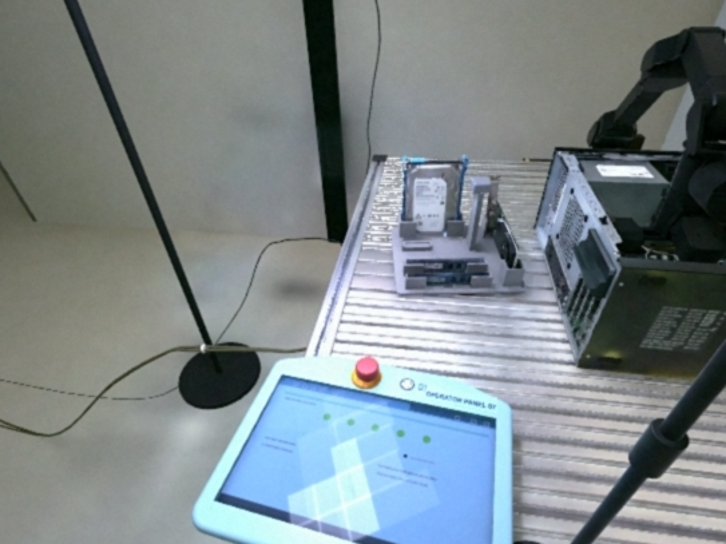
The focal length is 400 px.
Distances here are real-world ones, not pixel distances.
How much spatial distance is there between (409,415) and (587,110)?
1.689 metres

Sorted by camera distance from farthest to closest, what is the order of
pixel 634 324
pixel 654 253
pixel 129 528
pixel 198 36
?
pixel 198 36, pixel 129 528, pixel 654 253, pixel 634 324

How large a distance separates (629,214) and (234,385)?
1.332 metres

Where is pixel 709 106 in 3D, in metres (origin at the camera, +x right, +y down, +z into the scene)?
(0.419, -0.200, 0.476)

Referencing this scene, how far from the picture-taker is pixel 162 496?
121.1 centimetres

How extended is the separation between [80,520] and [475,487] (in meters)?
1.294

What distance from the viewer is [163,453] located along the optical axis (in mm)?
1315

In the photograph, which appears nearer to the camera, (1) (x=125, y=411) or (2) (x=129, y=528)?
(2) (x=129, y=528)

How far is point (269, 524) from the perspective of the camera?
1.245 ft

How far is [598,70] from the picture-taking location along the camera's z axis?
1550 mm

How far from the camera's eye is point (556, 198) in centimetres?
73.2

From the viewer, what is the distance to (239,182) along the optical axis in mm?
2129

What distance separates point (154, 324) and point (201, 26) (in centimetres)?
128.2

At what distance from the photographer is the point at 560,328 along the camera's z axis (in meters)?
0.603

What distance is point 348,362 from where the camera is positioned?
52.4 centimetres

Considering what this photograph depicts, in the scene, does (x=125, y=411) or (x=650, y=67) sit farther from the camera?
(x=125, y=411)

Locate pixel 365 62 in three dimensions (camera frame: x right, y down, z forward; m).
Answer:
(0.013, -0.874, 1.672)
